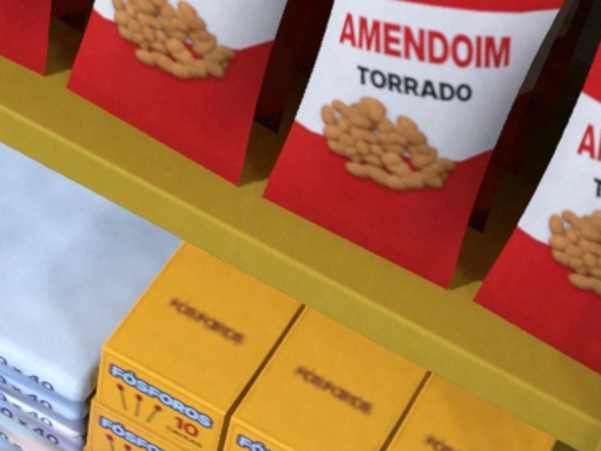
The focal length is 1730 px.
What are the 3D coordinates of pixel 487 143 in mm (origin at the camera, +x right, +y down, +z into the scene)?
(97, -43, 894)

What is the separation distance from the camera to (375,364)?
3.676 ft

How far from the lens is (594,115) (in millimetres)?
853

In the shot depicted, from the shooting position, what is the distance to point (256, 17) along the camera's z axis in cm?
90.6

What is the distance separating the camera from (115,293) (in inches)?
46.91

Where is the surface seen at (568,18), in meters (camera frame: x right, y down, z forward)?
(0.148, -0.114, 0.949)

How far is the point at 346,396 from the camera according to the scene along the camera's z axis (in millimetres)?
1103

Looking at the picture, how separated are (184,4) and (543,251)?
229mm

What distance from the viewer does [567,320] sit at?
0.929m

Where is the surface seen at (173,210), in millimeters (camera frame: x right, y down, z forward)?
(-71, -8, 982)

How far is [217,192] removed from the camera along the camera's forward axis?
0.981m

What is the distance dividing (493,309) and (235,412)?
20.6 cm

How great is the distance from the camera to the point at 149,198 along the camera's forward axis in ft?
3.229

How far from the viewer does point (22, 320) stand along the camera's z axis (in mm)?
1168
